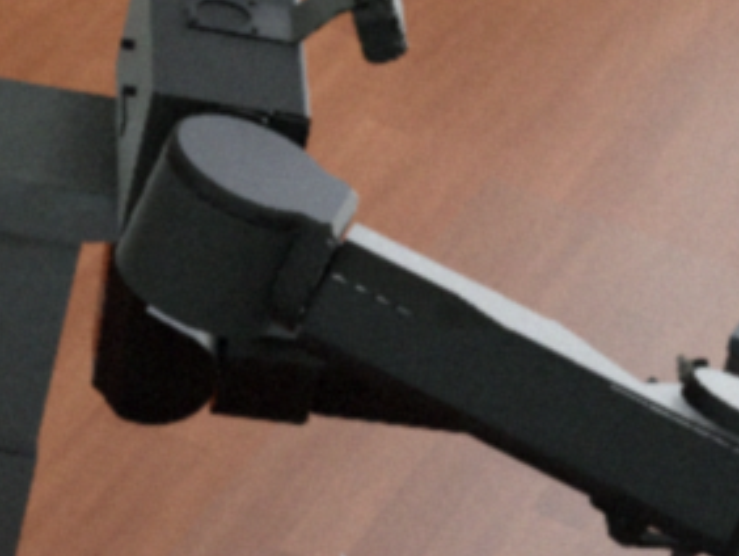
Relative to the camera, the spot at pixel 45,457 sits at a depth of 5.29 meters.
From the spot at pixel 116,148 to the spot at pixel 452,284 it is 0.33 meters.
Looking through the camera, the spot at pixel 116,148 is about 3.68 meters away.
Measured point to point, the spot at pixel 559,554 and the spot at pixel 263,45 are 1.82 meters apart.
